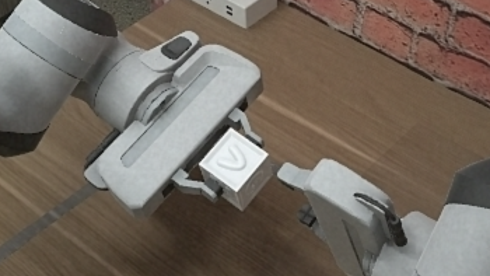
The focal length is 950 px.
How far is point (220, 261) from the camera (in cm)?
112.2
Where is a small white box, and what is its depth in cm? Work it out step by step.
Pixel: (240, 188)
Opposite edges: (221, 186), (256, 145)
Size in pixels = √((256 - 221)² + (186 - 145)²) = 54 px
Actual size ≈ 5.3 cm
Distance = focal length × actual size / size in pixels = 950 × 5.3 / 54 = 93.2 cm
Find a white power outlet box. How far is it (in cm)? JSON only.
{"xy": [245, 9], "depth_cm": 144.7}
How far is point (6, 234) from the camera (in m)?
1.155
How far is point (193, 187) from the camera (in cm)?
95.3
